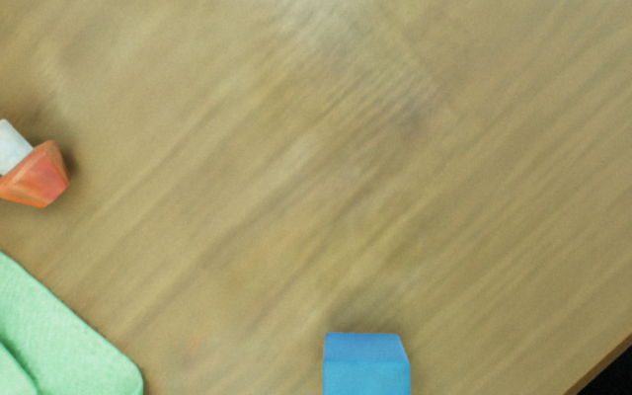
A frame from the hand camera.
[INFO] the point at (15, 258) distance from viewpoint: 20.5 cm
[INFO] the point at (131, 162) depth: 20.0 cm
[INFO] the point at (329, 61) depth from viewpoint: 19.5 cm
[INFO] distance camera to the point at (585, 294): 19.7 cm
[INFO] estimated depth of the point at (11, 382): 20.1 cm
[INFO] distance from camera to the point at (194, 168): 20.0 cm
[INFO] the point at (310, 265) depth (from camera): 20.0 cm
